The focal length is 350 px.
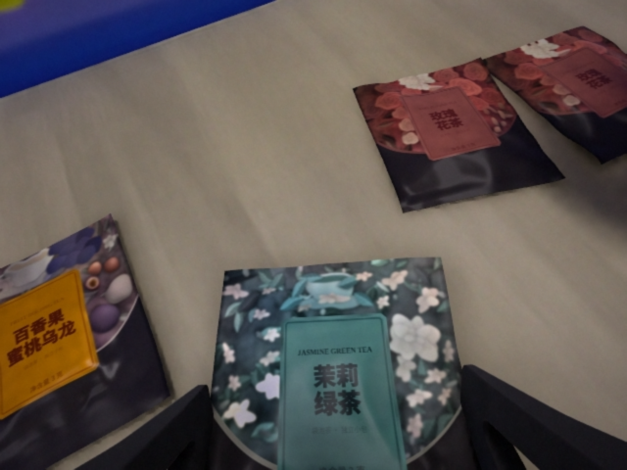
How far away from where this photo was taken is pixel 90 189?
185 millimetres

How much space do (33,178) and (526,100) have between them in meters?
0.27

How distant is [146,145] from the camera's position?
198 millimetres

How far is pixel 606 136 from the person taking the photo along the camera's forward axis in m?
0.18

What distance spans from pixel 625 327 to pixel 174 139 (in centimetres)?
22.7

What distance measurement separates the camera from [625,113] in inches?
7.31

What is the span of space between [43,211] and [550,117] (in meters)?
0.27

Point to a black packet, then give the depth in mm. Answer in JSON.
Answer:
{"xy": [438, 152], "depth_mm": 179}

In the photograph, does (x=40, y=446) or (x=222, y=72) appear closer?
(x=40, y=446)

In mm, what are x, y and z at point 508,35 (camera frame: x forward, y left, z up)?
(230, -127, 129)

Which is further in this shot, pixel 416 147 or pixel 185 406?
pixel 416 147

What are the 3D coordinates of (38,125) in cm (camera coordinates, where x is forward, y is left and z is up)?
(21.0, 16.3, 6.5)

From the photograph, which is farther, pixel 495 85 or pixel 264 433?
pixel 495 85

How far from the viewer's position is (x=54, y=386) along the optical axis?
0.431 ft

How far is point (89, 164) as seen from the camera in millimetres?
193

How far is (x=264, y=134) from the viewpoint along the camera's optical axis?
7.78 inches

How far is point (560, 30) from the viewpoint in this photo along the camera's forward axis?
229mm

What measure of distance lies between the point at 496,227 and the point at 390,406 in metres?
0.10
